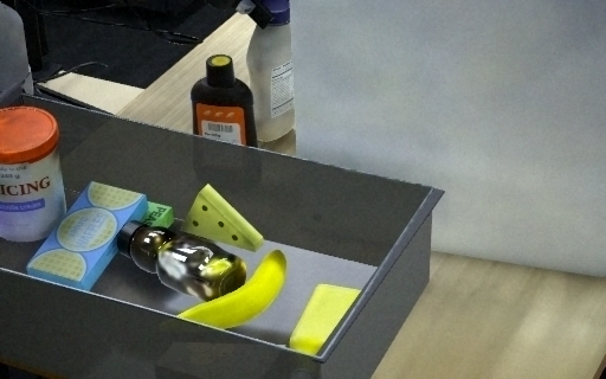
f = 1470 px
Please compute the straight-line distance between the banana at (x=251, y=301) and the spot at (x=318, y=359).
0.21 meters
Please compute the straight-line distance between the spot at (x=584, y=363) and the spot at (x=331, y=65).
0.38 meters
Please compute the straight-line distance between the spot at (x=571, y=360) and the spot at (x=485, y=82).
0.28 meters
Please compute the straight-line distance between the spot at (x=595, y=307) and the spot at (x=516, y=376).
0.13 meters
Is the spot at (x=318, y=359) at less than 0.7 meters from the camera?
no
